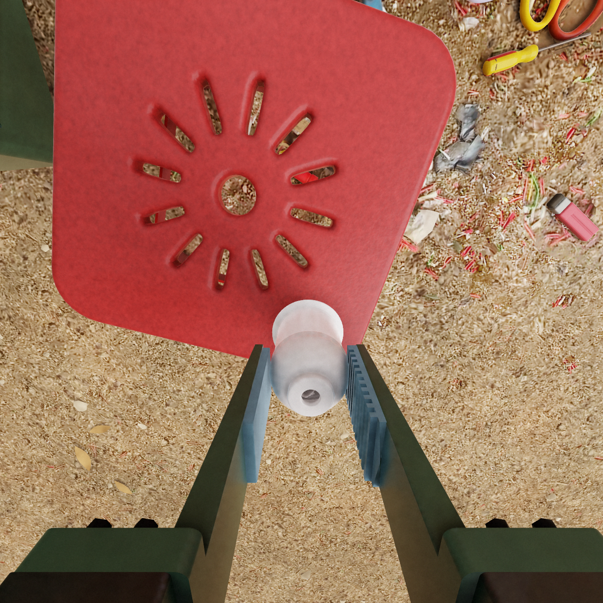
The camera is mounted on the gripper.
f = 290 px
I want to know how far the scissors at <553, 13> is from the surface at <187, 197>.
47.8 centimetres

Tell me the distance between the camera and the scissors at <553, 13>.
33.4 centimetres

Which has the larger distance to the camera, the surface at <185, 492> or the red plastic stool at <111, 248>?
the surface at <185, 492>

